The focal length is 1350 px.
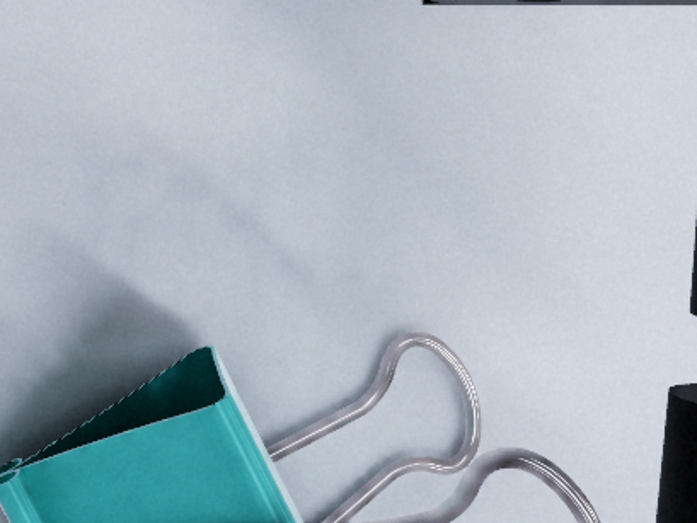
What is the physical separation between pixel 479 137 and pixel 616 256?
25 mm

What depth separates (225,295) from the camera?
0.490 ft

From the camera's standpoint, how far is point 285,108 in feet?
0.500

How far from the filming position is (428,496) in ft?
0.537

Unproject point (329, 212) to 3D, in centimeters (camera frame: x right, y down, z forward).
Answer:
(-0.2, -0.6, 15.6)

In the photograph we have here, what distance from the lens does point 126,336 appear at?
144 mm

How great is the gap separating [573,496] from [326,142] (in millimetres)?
55

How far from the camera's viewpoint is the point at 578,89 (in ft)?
0.568

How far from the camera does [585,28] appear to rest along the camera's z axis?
0.173 meters

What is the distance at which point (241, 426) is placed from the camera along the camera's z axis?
0.127m

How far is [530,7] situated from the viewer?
0.555 ft

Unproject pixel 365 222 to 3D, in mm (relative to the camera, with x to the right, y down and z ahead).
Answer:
(2, -5, 158)

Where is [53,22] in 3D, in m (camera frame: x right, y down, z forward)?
(-0.031, -0.025, 0.138)

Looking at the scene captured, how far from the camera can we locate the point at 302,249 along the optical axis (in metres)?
0.154

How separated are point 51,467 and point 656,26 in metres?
0.098
